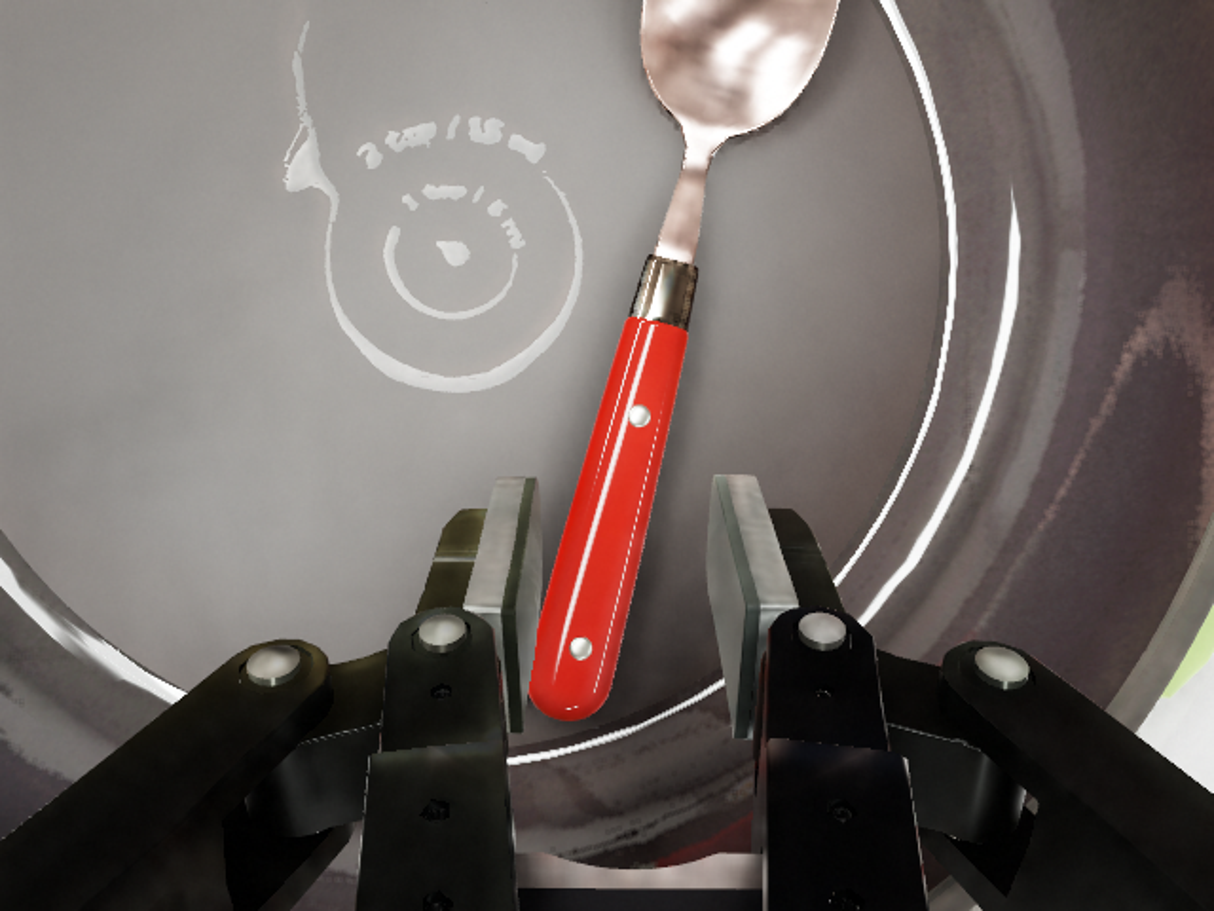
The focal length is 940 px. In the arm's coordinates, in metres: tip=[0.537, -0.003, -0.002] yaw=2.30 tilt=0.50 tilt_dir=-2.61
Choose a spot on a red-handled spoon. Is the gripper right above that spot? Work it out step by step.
Red-handled spoon: pixel (754, 46)
Going straight down, the gripper lands at: (597, 515)
Gap right in the image ≈ 0.036 m
Gap up in the image ≈ 0.105 m
Image right, in the arm's axes = (cos(yaw), sin(yaw)) = (cos(2.30), sin(2.30)) = (-0.666, 0.746)
Image up, in the arm's axes = (-sin(yaw), cos(yaw)) = (-0.746, -0.666)
Move = gap right × image right + gap up × image up = 0.036 × (-0.666, 0.746) + 0.105 × (-0.746, -0.666) = (-0.102, -0.043) m
New position = tip + move = (0.537, -0.003) + (-0.102, -0.043) = (0.435, -0.046) m
Length of the move = √((-0.102)² + (-0.043)²) = 0.111 m
Lined up (within 0.02 m)? 0.111 ≥ 0.02, so no
